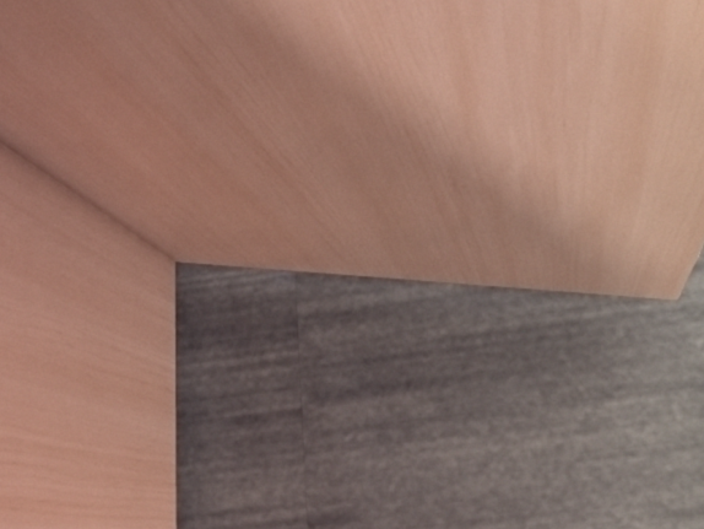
How far is the surface at (669, 248) from the surface at (194, 447)? Report lengths in inches. -> About 17.1 in
Which one is more in the foreground, the surface at (699, 513) or the surface at (309, 77)? -> The surface at (309, 77)
What is the distance between the camera and the surface at (669, 248)? Report lengths in inches. -> About 22.0 in
Quick check: how far is the surface at (86, 124) from the surface at (699, 513)? Report lengths in inches. -> About 20.5 in
